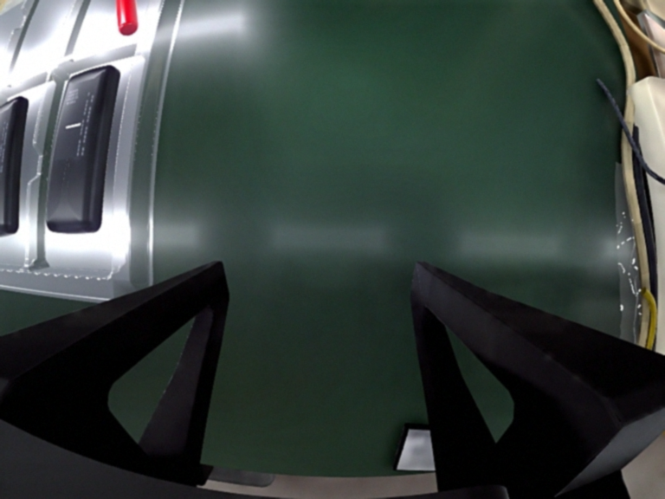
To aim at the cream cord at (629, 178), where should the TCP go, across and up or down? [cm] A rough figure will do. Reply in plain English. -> 21 centimetres right and 2 centimetres up to line up with the cream cord at (629, 178).
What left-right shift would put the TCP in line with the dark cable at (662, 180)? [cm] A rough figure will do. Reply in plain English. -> 21 centimetres right, more or less.
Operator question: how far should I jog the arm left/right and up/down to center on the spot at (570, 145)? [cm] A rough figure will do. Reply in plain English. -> You'd go 16 centimetres right and 3 centimetres up.
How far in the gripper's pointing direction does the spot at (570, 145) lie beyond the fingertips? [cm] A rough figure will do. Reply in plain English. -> Looks like 10 centimetres.
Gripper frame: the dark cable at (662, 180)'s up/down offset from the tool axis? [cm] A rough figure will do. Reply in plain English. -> Roughly 3 centimetres up.
